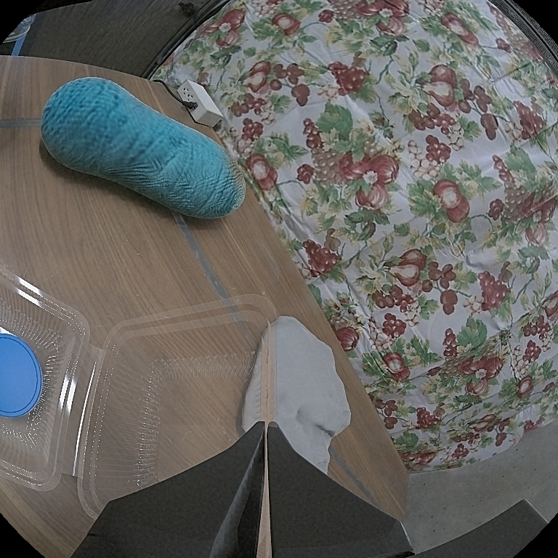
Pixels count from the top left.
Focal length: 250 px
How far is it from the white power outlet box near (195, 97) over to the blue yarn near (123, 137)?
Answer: 40.4 centimeters
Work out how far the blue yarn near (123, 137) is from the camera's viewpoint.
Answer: 20.1 centimeters
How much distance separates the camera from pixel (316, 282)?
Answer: 59.7 centimeters
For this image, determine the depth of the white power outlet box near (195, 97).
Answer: 47.7 centimeters
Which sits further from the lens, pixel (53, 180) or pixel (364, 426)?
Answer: pixel (364, 426)
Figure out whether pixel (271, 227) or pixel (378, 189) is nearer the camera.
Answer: pixel (378, 189)
